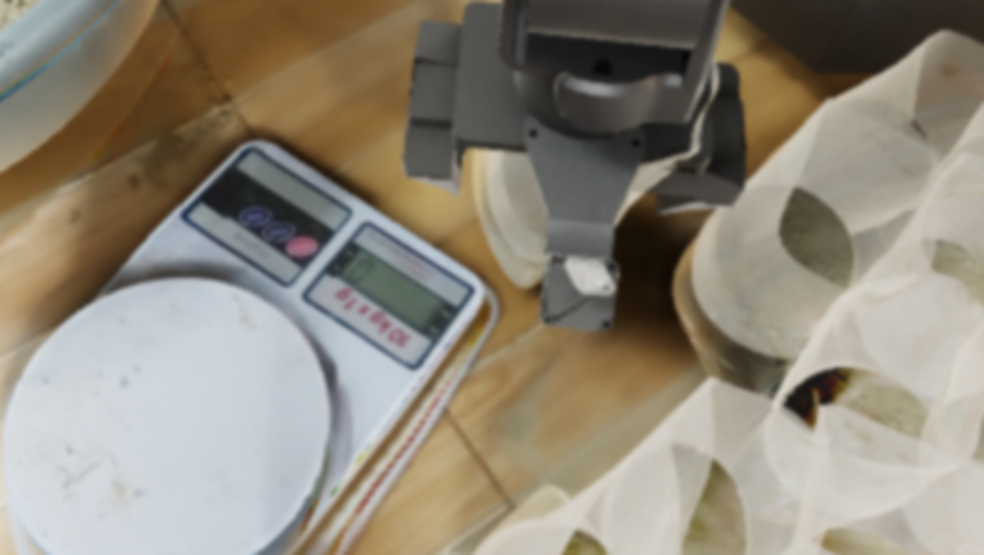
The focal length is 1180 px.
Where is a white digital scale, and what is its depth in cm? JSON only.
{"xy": [191, 376], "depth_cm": 52.4}
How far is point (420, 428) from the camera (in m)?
0.57
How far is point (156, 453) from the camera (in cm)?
50.8
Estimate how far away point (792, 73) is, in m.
0.68
